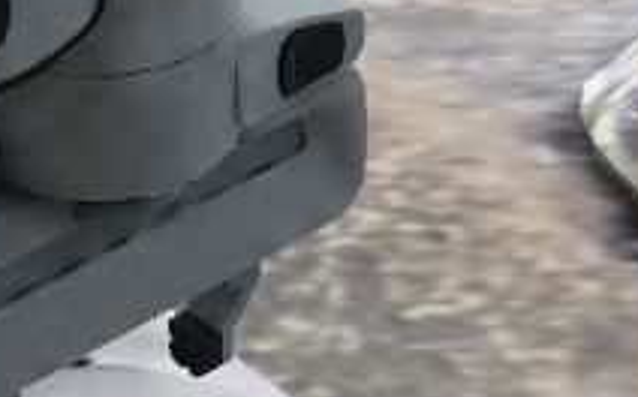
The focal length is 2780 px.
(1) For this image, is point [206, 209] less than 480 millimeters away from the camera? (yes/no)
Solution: no
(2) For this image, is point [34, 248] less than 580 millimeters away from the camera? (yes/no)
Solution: no
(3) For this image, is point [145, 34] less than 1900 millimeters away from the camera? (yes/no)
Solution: yes
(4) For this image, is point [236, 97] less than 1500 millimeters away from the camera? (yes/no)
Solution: yes
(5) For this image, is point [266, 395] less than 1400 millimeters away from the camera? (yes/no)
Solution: yes
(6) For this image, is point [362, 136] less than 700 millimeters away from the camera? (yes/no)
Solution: no
